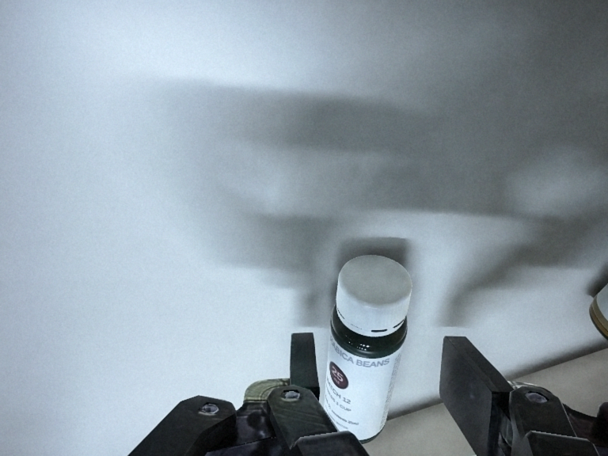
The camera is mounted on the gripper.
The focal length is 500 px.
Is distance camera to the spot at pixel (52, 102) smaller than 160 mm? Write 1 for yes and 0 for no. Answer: 1
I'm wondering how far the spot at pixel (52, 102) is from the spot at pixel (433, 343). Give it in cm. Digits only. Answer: 14.7
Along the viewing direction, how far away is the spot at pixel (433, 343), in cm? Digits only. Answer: 18.6
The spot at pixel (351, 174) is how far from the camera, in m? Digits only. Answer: 0.136
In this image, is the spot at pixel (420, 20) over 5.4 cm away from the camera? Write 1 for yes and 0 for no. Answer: 1
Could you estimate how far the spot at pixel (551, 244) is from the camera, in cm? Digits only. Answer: 15.5
